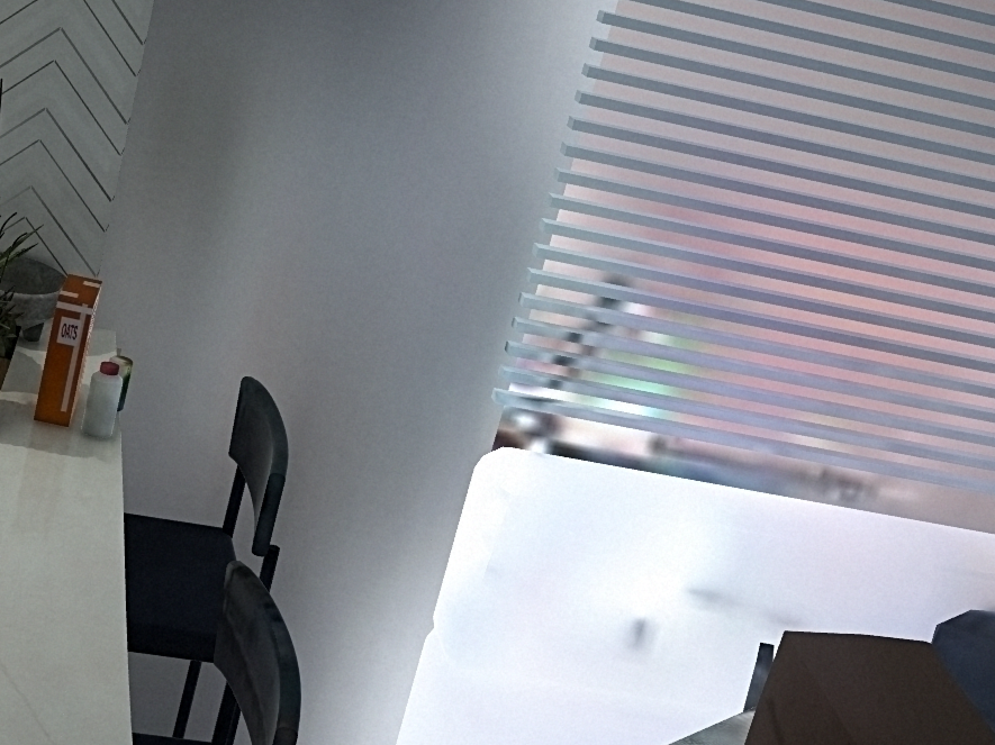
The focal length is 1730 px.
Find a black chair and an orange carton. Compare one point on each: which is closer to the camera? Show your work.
Black chair: at (246, 639), depth ≈ 226.3 cm
Orange carton: at (84, 298), depth ≈ 272.6 cm
Compare the depths: 226.3 < 272.6
Closer to the camera: black chair
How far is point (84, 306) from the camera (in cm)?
270.0
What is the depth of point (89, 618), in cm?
216.8
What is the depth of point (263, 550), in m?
2.699
